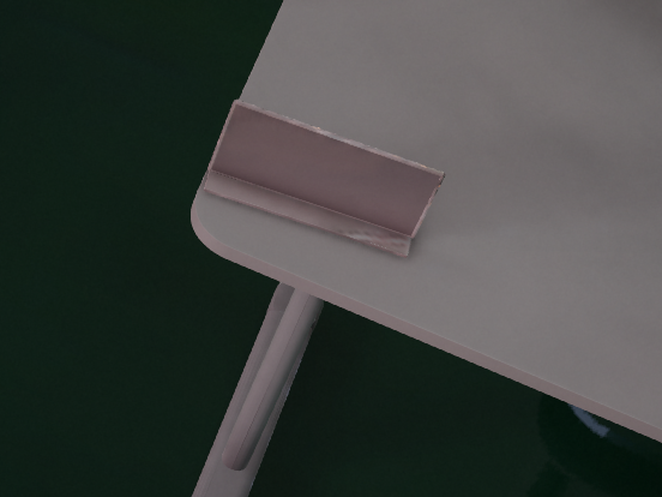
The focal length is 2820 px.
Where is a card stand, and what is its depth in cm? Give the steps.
Position in the image: (378, 187)
Opposite edges: (217, 143), (424, 217)
Span in the image = √((424 − 217)² + (217 − 143)²) = 220 px
True span ≈ 20.5 cm
Distance = focal length × true span / span in the image = 2820 × 20.5 / 220 = 262.8 cm
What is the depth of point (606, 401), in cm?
260.9
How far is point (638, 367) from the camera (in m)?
2.65
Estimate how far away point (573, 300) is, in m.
2.68
